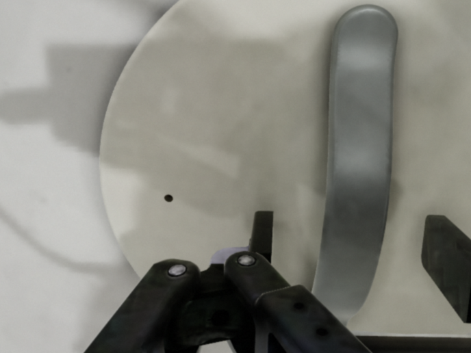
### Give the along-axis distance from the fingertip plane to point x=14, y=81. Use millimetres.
13 millimetres.

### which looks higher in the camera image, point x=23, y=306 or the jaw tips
The jaw tips.

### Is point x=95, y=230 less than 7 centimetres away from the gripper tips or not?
No.

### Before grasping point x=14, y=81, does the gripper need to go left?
Yes.

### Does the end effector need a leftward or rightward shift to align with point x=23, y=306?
Left.

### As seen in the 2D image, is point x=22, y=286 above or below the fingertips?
Below.

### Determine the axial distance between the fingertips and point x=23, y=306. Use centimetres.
3.8 centimetres.

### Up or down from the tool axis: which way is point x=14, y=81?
Up.

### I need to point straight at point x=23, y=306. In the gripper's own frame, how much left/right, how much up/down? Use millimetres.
164 millimetres to the left; 66 millimetres down.

